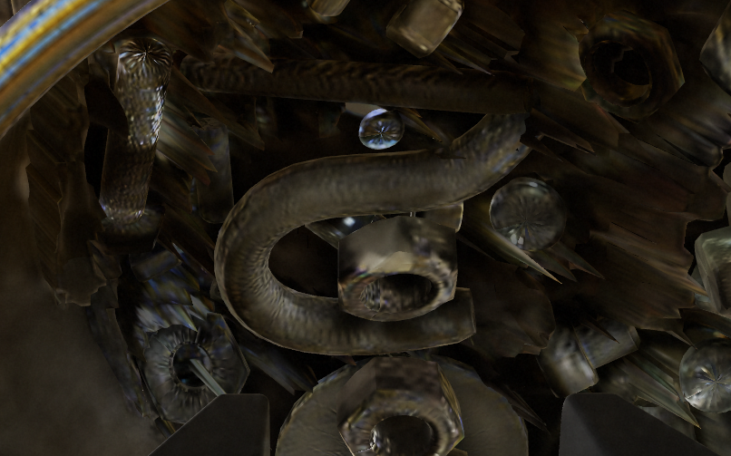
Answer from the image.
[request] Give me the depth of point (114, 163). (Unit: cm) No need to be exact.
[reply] ~17 cm
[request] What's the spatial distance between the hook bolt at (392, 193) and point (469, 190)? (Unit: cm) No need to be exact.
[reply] ~1 cm
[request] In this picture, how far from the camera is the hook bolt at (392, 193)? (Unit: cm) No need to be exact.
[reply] ~15 cm
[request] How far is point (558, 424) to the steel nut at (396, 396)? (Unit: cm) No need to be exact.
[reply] ~3 cm
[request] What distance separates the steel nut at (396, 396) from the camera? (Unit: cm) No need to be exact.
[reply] ~16 cm
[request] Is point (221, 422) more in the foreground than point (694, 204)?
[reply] Yes
